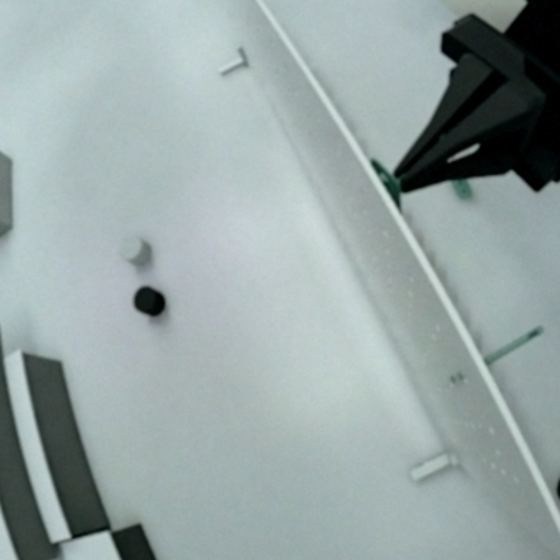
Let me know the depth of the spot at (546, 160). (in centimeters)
21.3 centimeters
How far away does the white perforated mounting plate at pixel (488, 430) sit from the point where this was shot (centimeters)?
17.0 centimeters
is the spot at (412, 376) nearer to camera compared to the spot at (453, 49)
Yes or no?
no
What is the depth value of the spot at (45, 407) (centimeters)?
55.3 centimeters
